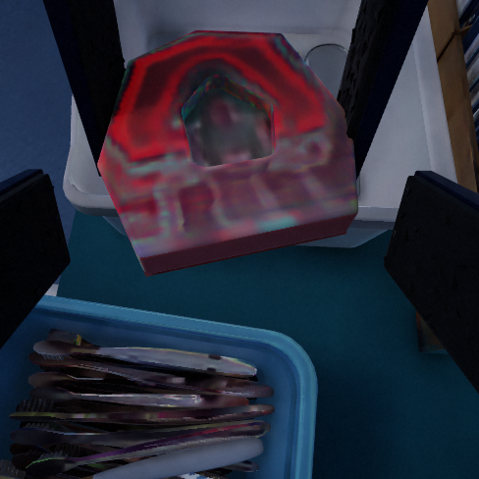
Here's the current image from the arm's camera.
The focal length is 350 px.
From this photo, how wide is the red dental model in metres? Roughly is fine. 0.07
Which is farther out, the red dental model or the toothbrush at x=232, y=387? toothbrush
